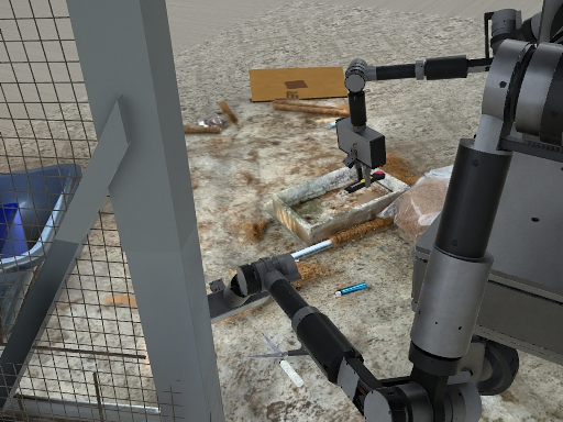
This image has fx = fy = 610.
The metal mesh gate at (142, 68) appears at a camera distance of 0.6 m.
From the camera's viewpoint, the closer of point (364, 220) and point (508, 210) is point (508, 210).
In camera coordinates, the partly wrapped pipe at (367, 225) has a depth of 1.6 m.
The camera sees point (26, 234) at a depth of 1.7 m.
